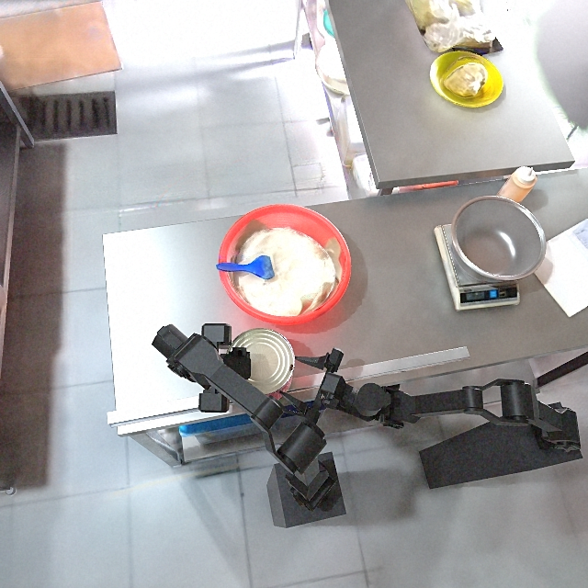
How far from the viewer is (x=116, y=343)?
132.2 centimetres

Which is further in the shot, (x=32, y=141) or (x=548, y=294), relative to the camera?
(x=32, y=141)

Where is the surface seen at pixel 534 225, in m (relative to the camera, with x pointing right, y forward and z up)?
(0.616, 1.361, 0.176)

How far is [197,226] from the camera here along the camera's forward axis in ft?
4.82

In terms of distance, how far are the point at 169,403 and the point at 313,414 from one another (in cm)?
35.7

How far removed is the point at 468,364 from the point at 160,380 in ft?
2.55

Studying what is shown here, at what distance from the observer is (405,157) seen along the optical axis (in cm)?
150.1

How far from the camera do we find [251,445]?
1.93 metres

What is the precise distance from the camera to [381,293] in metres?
1.43

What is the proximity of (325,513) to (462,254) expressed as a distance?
0.69 metres

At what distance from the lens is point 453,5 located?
1658 mm

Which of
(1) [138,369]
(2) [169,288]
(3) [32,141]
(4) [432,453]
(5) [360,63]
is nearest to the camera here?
(1) [138,369]

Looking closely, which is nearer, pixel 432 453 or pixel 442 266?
pixel 442 266

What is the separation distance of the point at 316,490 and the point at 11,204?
1.79 meters

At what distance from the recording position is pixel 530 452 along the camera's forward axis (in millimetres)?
1289

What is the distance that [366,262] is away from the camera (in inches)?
57.52

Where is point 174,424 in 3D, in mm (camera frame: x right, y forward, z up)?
(-284, 1255, -308)
